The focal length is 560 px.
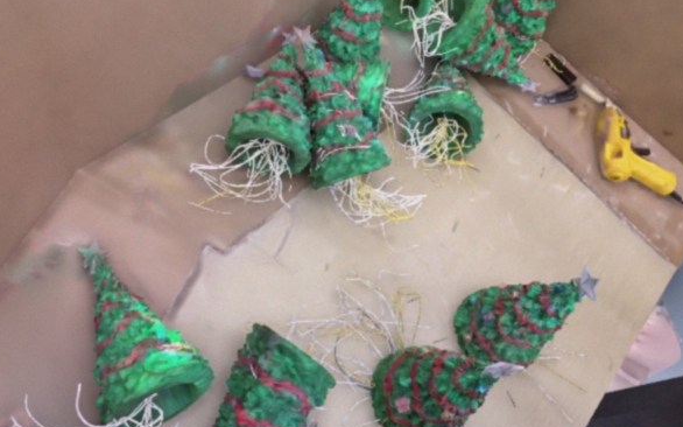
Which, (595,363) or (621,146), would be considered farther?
(621,146)

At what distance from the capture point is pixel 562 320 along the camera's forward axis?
1.918ft

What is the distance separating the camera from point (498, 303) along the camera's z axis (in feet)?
2.043

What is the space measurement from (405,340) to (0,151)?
0.456m

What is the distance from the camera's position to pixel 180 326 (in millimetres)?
592

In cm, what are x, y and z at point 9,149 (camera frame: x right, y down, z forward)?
(-29.1, -5.6, 48.2)

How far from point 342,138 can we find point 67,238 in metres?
0.318

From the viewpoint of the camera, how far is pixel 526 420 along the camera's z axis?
2.156 feet

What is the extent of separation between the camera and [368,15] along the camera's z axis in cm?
70.5

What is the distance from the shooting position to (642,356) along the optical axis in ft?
4.580

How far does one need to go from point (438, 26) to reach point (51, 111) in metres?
0.542

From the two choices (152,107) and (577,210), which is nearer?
(152,107)

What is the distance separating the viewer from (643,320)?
76.5 centimetres

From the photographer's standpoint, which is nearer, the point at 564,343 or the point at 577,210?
the point at 564,343

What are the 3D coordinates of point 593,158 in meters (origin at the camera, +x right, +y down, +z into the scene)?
(0.378, -0.083, 0.862)

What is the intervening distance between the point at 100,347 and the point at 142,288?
0.090 meters

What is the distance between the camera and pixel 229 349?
596mm
